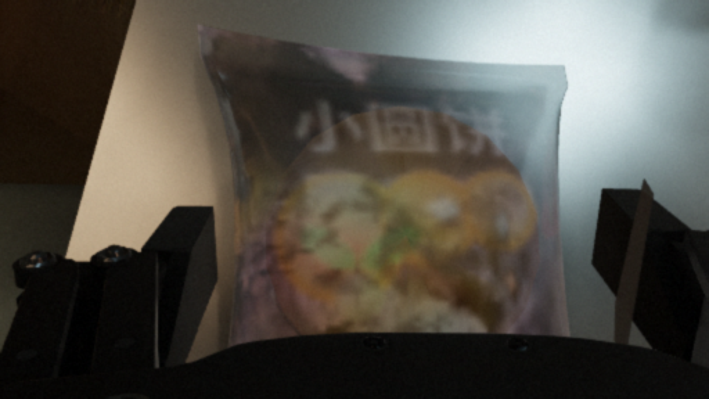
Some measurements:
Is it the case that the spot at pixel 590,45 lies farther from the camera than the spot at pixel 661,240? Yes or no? yes
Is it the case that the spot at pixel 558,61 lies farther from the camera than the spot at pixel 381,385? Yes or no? yes
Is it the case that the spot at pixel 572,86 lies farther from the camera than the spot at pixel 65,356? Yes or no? yes
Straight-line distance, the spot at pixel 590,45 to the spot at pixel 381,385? 120 millimeters
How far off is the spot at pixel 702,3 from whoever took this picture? 163 millimeters
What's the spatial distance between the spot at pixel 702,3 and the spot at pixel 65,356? 152 millimeters
